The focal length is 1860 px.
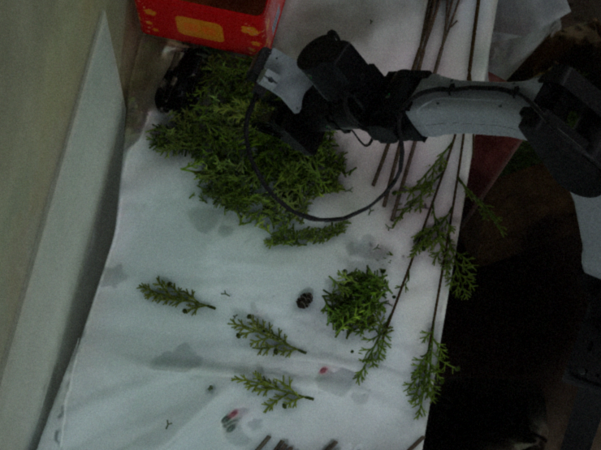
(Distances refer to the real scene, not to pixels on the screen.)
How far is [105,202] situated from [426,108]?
1.910 ft

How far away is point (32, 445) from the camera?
7.714ft

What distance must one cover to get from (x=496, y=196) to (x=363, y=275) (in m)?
0.730

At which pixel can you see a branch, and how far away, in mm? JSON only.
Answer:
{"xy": [418, 245], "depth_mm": 2451}

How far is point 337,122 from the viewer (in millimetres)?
2295

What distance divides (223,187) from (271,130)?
138 millimetres

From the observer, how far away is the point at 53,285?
233.5 centimetres

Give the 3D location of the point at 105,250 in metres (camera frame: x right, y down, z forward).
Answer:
(-0.275, 0.035, 2.611)

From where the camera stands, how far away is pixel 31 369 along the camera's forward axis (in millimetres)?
2286

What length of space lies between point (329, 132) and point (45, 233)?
0.445 metres

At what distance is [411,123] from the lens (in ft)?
7.212

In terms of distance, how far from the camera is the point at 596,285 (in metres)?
2.294

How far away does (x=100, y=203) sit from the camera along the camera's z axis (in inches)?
99.74

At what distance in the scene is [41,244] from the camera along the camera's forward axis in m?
2.241

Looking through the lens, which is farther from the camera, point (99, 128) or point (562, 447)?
point (562, 447)

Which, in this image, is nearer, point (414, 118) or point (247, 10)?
point (414, 118)

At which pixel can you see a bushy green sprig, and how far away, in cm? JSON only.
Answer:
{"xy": [194, 130], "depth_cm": 254.6}

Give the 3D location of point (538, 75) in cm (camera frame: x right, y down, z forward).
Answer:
(41.2, -25.9, 325.5)
